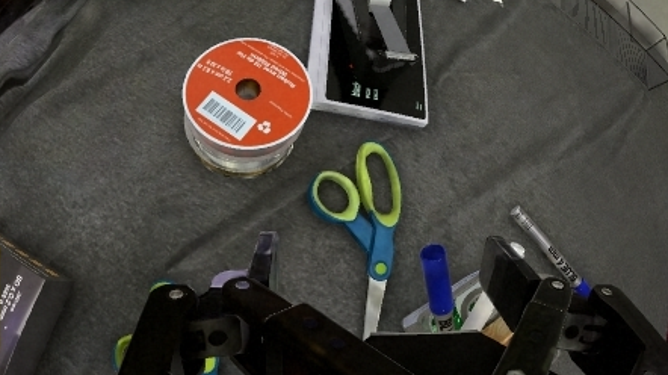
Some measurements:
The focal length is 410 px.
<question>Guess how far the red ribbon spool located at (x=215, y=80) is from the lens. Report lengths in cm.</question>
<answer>Around 29.3 centimeters.</answer>
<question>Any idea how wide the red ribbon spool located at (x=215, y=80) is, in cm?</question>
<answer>Around 9.8 centimeters.</answer>
